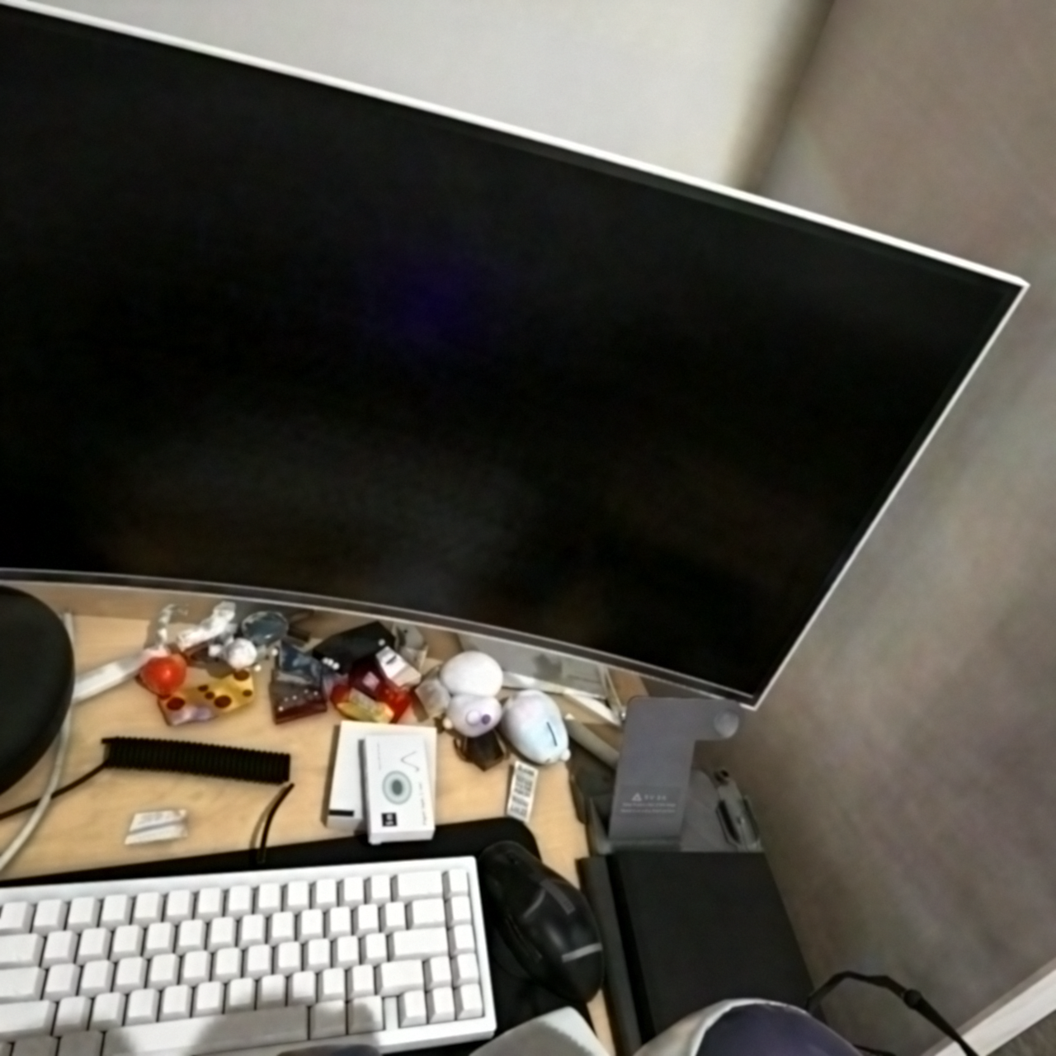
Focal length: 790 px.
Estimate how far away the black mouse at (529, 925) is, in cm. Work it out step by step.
True span ≈ 7.9 cm
Opposite edges: (490, 933), (592, 913)
Span in the image = √((592 − 490)² + (933 − 913)²) = 104 px
Depth = focal length × true span / span in the image = 790 × 7.9 / 104 = 60.0 cm
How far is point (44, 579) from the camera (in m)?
0.645
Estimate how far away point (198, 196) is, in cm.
48.3
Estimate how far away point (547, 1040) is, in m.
0.329
